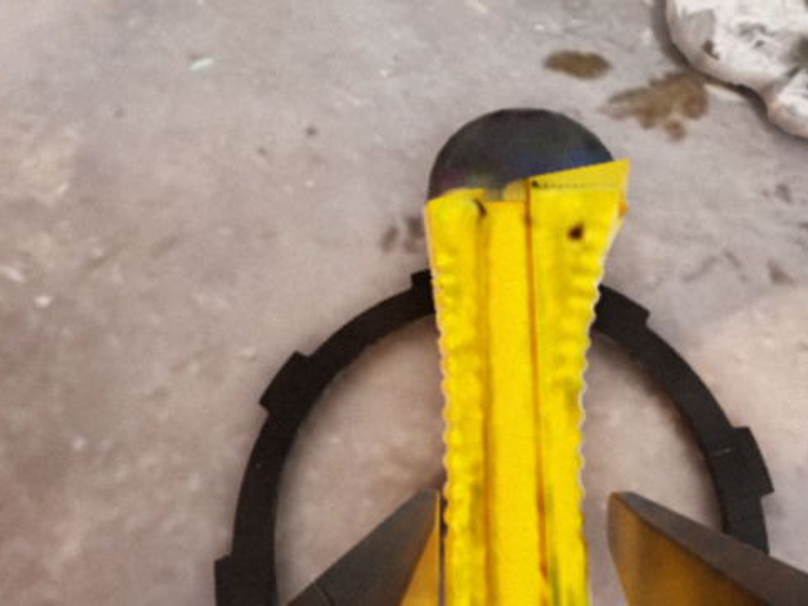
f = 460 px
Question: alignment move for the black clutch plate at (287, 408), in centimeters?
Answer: 4.9 cm to the left, 1.4 cm up

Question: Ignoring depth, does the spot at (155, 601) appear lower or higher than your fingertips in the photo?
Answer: lower

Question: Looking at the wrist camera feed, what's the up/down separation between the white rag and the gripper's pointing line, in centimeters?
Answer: 9.5 cm up

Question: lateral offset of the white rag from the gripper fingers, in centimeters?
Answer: 8.3 cm to the right

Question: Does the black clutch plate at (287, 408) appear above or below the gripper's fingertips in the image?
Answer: above

